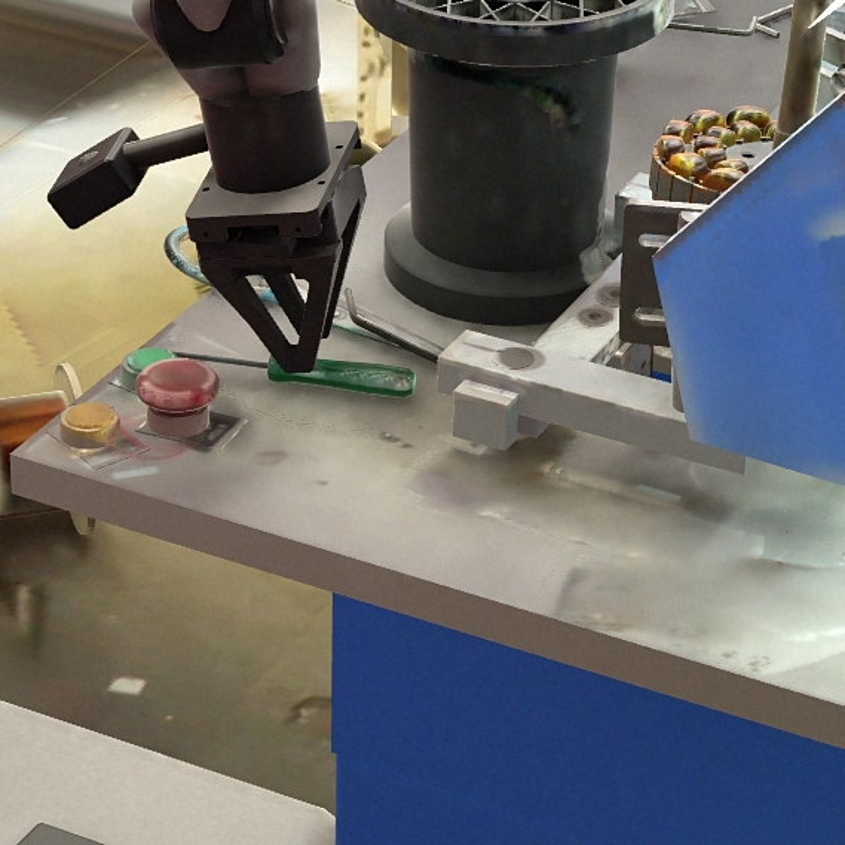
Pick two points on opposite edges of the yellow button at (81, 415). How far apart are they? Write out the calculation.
Actual size ≈ 2.3 cm
Opposite edges: (65, 415), (113, 415)
Size in the image = 113 - 65 = 48 px
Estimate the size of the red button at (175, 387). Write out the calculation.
Actual size ≈ 4.0 cm
Opposite edges: (136, 387), (219, 387)
Size in the image = 219 - 136 = 83 px
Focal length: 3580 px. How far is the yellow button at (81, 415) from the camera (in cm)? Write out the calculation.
Distance = focal length × actual size / size in the image = 3580 × 2.3 / 48 = 171.5 cm
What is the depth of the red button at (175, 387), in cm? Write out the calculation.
Distance = focal length × actual size / size in the image = 3580 × 4.0 / 83 = 172.5 cm
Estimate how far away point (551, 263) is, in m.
1.821
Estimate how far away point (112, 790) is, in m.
2.498
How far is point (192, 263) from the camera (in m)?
1.863
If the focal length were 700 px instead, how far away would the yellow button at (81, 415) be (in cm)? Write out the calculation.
Distance = focal length × actual size / size in the image = 700 × 2.3 / 48 = 33.5 cm
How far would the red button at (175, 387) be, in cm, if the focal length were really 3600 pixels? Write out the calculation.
Distance = focal length × actual size / size in the image = 3600 × 4.0 / 83 = 173.5 cm
